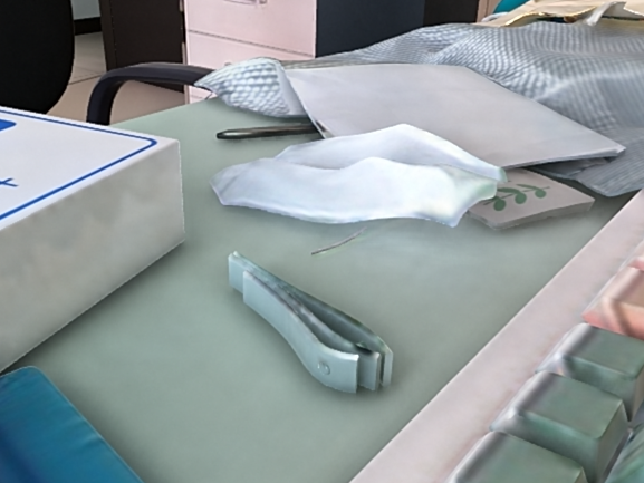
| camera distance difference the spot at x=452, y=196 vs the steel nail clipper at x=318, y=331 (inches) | 1.7 |
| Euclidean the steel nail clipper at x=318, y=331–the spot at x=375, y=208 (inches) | 2.4 |
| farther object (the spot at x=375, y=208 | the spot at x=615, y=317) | spot at x=375, y=208 |
